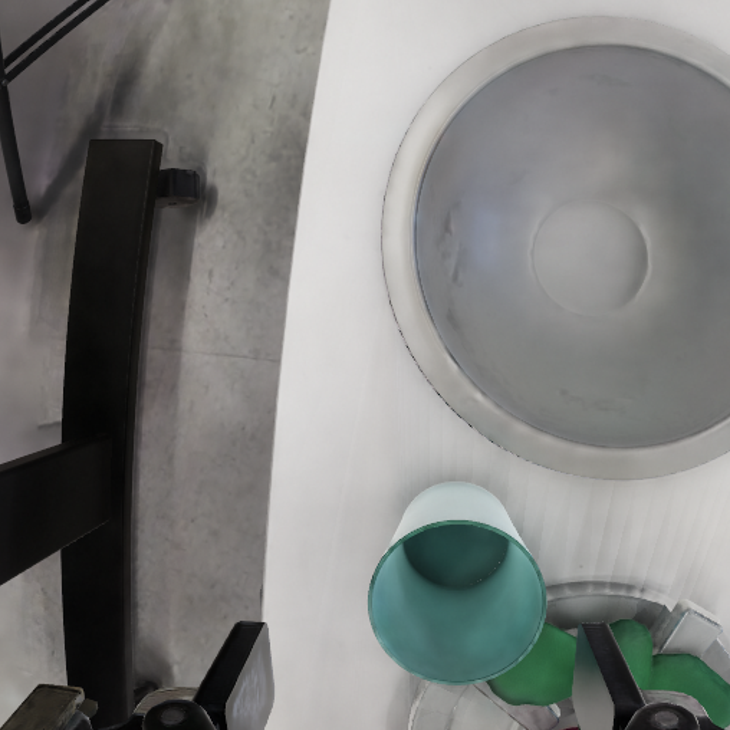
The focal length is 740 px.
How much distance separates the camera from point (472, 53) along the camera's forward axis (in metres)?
0.24

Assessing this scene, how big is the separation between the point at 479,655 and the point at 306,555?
82mm

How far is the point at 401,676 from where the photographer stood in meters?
0.26

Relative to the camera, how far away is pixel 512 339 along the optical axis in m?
0.29

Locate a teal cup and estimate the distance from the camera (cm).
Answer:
(459, 566), 24.7 cm

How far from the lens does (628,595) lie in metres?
0.23

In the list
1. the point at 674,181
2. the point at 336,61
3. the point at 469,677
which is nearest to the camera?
the point at 469,677

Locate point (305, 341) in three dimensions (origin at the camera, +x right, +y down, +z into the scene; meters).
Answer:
(-0.020, -0.008, 0.252)

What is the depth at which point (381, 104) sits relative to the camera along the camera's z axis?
245mm

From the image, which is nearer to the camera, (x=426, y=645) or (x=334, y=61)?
(x=426, y=645)

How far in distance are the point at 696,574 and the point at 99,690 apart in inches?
24.57

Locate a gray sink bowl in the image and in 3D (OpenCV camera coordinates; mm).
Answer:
(564, 283), at (83, -35, 301)

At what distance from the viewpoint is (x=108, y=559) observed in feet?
2.13

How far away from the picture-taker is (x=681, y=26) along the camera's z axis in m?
0.23

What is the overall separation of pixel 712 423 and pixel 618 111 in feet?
0.42

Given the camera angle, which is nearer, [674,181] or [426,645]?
[426,645]

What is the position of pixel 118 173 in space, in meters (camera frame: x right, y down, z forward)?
(-0.224, -0.174, 0.630)

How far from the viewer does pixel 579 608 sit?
0.23m

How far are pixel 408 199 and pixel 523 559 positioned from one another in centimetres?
12.2
